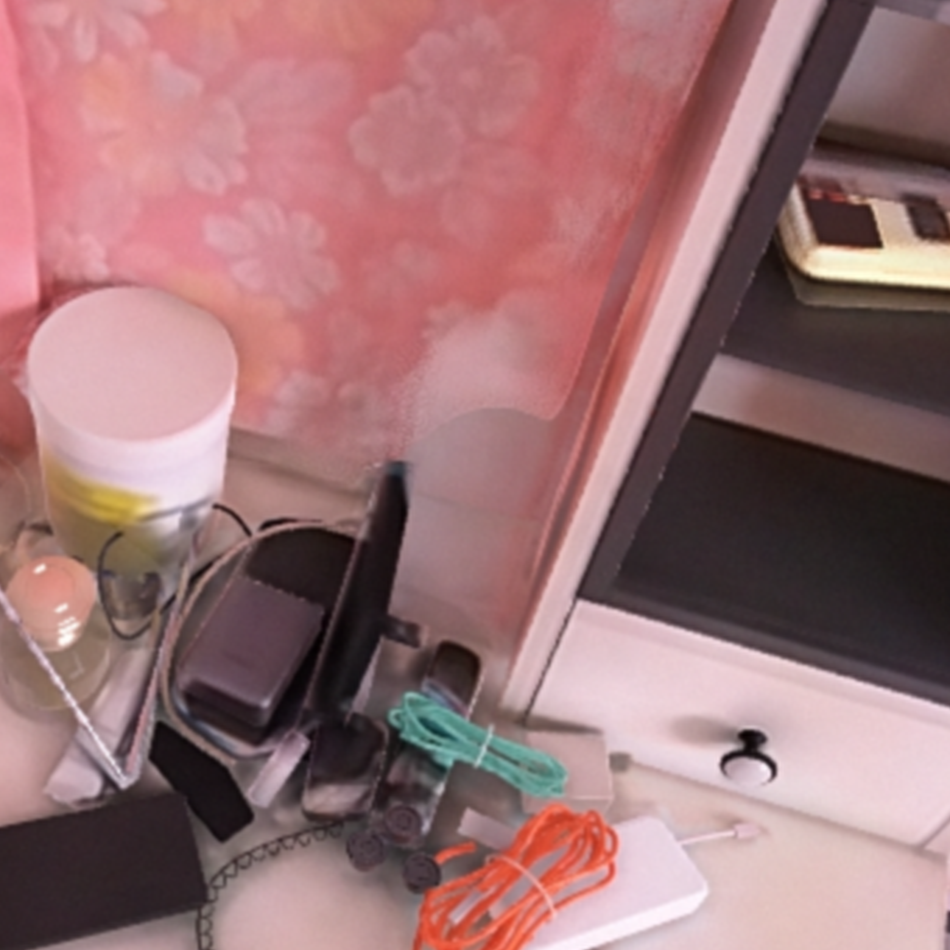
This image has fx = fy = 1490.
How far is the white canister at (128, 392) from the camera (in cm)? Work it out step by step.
Physical size ≈ 13.9 cm
Endpoints: (112, 527), (141, 287)
Apparent size = √((141 − 112)² + (527 − 287)²) = 242 px
Distance = focal length × physical size / apparent size = 1490 × 13.9 / 242 = 85.6 cm
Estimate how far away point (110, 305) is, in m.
0.848
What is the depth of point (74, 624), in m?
0.796
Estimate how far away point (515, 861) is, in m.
0.794
